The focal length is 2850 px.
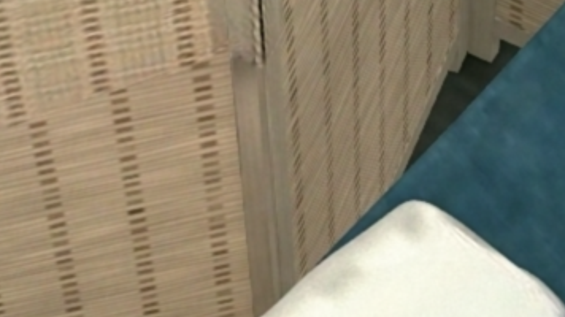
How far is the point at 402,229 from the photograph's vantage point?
6.574 ft

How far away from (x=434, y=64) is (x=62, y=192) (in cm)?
66.6

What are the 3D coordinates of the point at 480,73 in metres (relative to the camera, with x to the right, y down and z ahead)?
(0.207, -0.089, 3.004)

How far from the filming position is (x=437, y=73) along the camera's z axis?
2.907 metres

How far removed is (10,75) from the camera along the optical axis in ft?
7.084

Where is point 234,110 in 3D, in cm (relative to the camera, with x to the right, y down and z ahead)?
(-3.9, -3.9, 226.9)

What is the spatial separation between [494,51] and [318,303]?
1.068m

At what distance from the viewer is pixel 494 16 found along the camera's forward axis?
9.646 ft

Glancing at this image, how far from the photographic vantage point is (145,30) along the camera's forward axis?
2.152 meters

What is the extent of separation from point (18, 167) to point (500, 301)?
1.561 ft

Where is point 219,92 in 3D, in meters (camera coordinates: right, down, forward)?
(-0.049, -0.052, 2.244)

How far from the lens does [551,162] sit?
2069mm

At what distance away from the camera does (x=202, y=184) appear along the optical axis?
2.350m

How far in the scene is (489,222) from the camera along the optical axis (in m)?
2.044

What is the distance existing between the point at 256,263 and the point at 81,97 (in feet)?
1.072

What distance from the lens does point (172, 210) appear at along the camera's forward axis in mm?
2371
